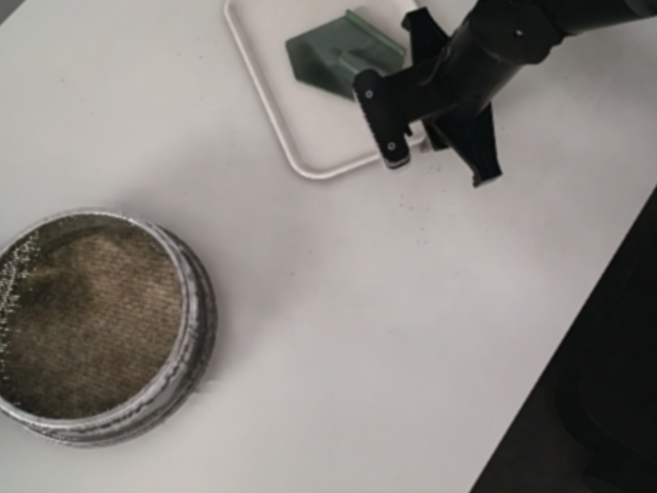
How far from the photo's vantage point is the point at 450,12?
0.813 meters

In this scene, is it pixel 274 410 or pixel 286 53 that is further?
pixel 286 53

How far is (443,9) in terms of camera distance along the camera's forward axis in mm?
815

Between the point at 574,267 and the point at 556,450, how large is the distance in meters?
0.771

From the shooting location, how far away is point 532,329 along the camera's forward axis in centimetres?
67.6

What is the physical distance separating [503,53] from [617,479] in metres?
0.941

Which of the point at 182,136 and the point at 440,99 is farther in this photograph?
the point at 182,136

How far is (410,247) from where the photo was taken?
71.0 centimetres

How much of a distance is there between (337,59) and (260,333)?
1.009 ft

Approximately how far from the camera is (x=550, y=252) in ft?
2.308

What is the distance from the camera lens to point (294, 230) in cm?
72.1

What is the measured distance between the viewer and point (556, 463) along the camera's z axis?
4.420 ft

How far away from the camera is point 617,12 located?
1.415 feet

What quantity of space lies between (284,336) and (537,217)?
269 mm

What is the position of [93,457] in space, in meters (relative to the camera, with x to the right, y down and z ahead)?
(-0.210, 0.189, 0.644)

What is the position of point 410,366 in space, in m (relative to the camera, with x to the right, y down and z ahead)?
(0.074, 0.109, 0.666)

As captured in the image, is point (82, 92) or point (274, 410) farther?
point (82, 92)
